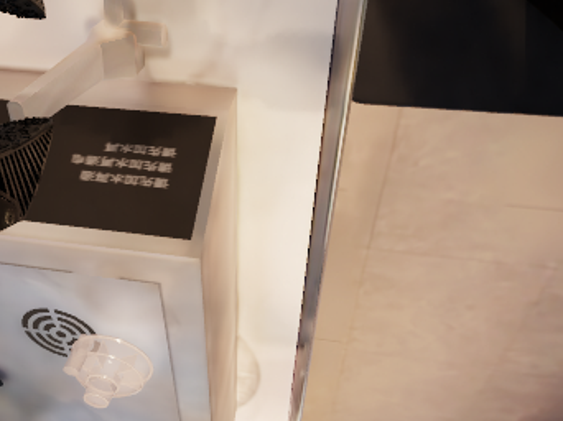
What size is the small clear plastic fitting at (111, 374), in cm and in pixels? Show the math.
True size ≈ 7.2 cm
Edge pixels: (74, 343), (134, 393)
Apparent size = √((134 − 74)² + (393 − 343)²) = 78 px
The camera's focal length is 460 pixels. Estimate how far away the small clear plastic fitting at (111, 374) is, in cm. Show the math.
Depth = focal length × true size ÷ apparent size = 460 × 7.2 ÷ 78 = 42.5 cm
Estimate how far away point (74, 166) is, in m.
0.336
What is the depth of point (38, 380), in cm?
47.5
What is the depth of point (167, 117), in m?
0.352
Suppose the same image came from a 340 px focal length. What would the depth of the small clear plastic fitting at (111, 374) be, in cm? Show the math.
Depth = focal length × true size ÷ apparent size = 340 × 7.2 ÷ 78 = 31.4 cm
